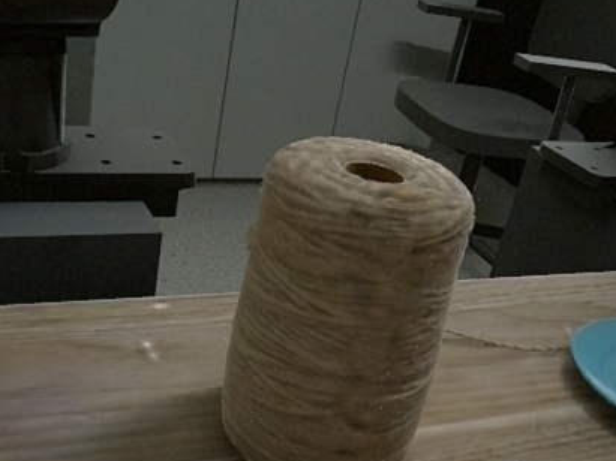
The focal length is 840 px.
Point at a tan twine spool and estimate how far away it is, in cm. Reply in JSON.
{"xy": [352, 228], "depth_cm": 24.0}
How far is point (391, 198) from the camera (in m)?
0.246
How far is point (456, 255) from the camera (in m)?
0.259
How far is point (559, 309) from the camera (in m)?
0.441
